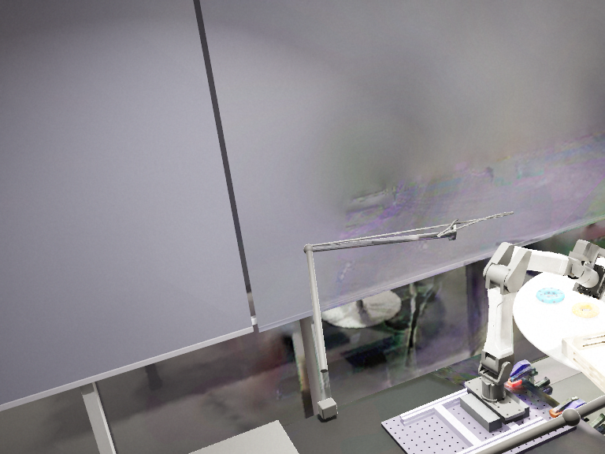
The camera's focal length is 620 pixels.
> From the viewpoint of this shot, is the blue ring @ (549, 291) under 0.99 m away?
Nope.
> Camera-to-orange ring @ (595, 309) range? Round it. Tell me briefly.
Somewhere near 2.1 m.
> Of point (518, 321) and point (524, 258), is the latter farther from the camera?
Nope.
> Camera distance of point (471, 412)? Round it. Answer in a sentence.
That's 1.8 m.
> Depth reading at point (566, 348)? Round it. Tell me briefly.
Roughly 1.9 m from the viewpoint.
> Checking: how far is point (580, 251) from my camera right now? Round it. Answer in a sentence.
Point (580, 251) sits about 1.9 m away.
> Checking: how far is point (235, 444) from my camera right now? Round it. Answer in a sentence.
That's 1.8 m.
> How far away does point (528, 372) sit from the point where this was shot? Round it. Answer in a sentence.
Its depth is about 2.0 m.
